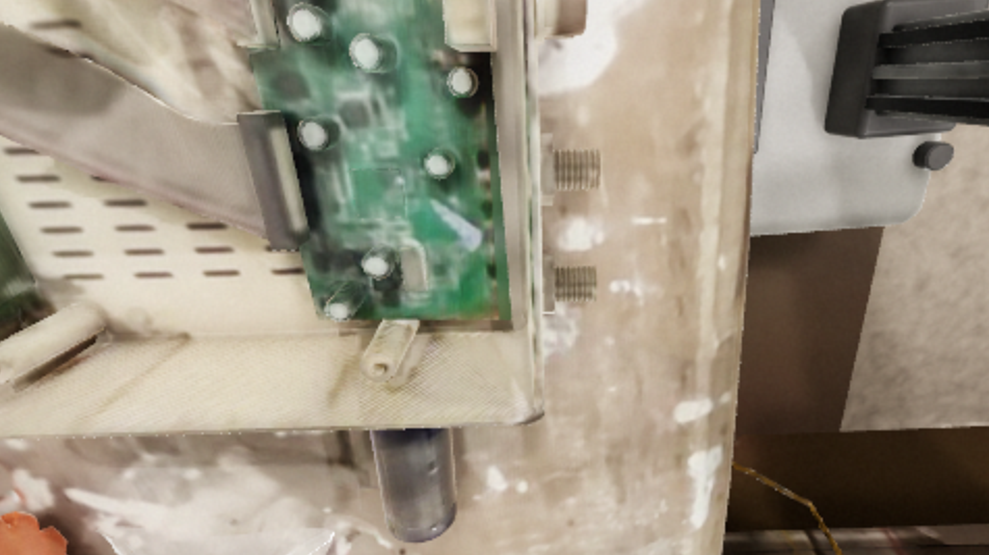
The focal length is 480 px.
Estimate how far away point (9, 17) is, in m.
0.10
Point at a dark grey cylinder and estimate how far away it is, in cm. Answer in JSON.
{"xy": [414, 462], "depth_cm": 13.1}
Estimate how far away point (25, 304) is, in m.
0.13
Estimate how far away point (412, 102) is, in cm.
10.1
